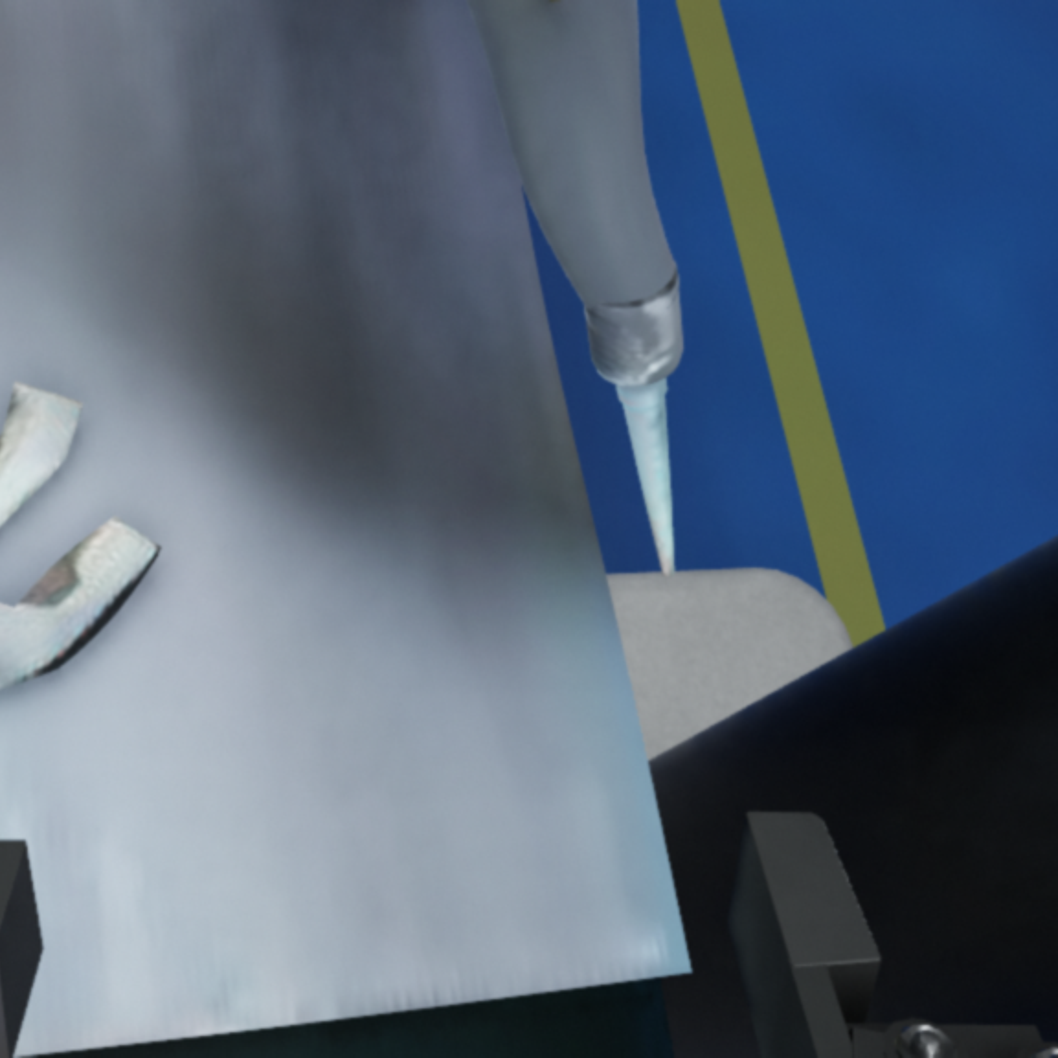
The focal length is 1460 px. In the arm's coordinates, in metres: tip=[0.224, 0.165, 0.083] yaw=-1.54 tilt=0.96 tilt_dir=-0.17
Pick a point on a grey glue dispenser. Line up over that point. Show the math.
Grey glue dispenser: pixel (618, 245)
Spot straight below the gripper: (168, 1014)
Offset right in the image ≈ 0.059 m
Offset up in the image ≈ 0.122 m
Image right, in the arm's axes = (cos(yaw), sin(yaw)) = (cos(-1.54), sin(-1.54)) = (0.031, -1.000)
Image up, in the arm's axes = (-sin(yaw), cos(yaw)) = (1.000, 0.031)
Move = offset right · image right + offset up · image up = 0.059 · (0.031, -1.000) + 0.122 · (1.000, 0.031) = (0.124, -0.055) m
New position = tip + move = (0.224, 0.165) + (0.124, -0.055) = (0.348, 0.110) m
Distance to move = √(0.124² + (-0.055)²) = 0.136 m
Lined up to begin with (within 0.02 m)? 0.136 ≥ 0.02, so no
